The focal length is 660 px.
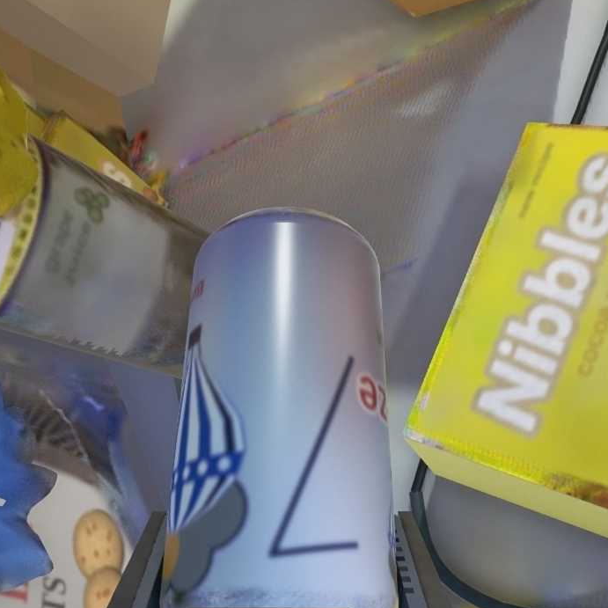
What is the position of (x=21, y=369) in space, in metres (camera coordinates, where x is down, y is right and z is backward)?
(0.030, -0.130, -0.301)

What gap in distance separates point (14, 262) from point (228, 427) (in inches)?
5.11

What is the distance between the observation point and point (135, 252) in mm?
278

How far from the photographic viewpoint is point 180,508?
0.156 m

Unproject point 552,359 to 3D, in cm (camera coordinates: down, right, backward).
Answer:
(1.7, 7.5, -20.1)

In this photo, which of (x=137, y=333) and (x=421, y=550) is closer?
(x=421, y=550)

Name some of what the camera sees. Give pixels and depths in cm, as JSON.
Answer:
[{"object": "black glue gun cord", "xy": [603, 48], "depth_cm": 28.1}]

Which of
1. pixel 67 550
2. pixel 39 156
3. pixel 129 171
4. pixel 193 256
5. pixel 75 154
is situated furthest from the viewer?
pixel 129 171

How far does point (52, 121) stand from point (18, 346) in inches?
5.27

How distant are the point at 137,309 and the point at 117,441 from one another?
0.270ft

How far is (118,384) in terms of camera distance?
1.325 feet

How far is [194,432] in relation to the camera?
16.2 cm

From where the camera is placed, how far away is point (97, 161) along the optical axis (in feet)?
1.256

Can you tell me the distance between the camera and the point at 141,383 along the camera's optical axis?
1.285 ft

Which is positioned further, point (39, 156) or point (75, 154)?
point (75, 154)

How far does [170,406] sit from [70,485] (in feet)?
0.286

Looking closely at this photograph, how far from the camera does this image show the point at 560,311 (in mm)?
204

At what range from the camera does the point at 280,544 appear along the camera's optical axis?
0.461 feet
